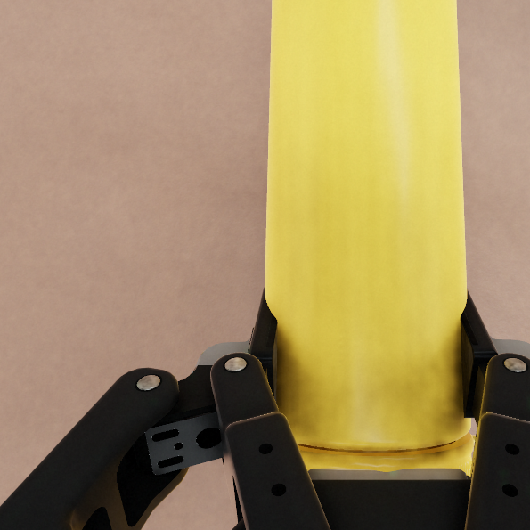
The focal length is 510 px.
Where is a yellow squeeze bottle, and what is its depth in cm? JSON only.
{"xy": [398, 170], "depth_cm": 13.3}
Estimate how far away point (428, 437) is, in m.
0.12
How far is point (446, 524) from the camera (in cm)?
8.4
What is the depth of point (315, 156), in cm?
13.7
